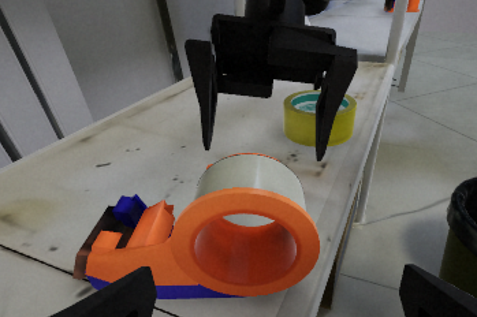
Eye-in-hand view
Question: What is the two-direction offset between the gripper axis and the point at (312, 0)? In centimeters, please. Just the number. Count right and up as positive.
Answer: [3.4, 10.9]

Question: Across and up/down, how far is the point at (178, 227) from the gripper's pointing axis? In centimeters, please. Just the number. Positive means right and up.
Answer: [-5.5, -1.8]

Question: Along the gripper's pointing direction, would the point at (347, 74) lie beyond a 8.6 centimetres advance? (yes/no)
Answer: Yes

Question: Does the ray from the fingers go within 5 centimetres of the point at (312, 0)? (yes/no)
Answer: No

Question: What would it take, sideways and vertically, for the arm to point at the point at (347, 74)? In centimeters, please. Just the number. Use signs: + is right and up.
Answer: [5.5, 5.1]

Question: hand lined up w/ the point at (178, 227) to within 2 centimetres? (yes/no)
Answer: No

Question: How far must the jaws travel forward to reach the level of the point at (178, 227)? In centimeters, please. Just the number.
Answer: 6.0

